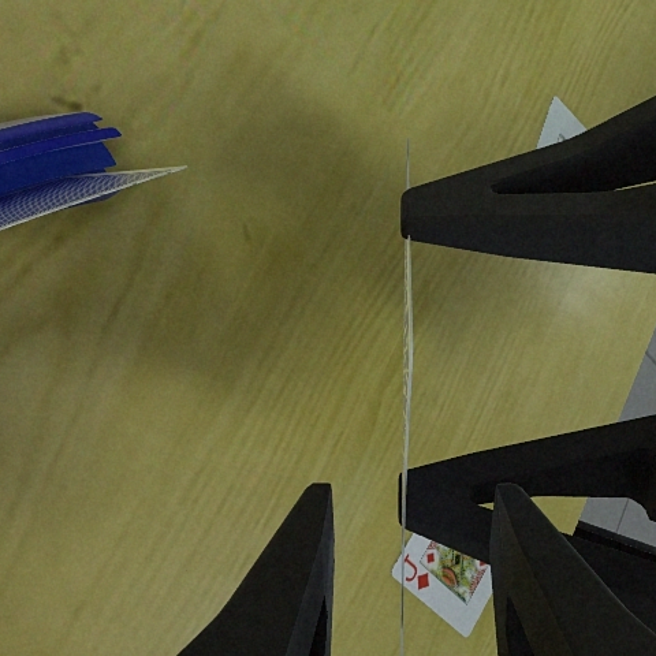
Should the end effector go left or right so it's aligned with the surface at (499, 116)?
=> Right
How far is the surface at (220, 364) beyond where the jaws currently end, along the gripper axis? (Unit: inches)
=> 7.2 inches
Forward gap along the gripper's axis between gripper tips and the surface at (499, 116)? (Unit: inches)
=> 13.2 inches
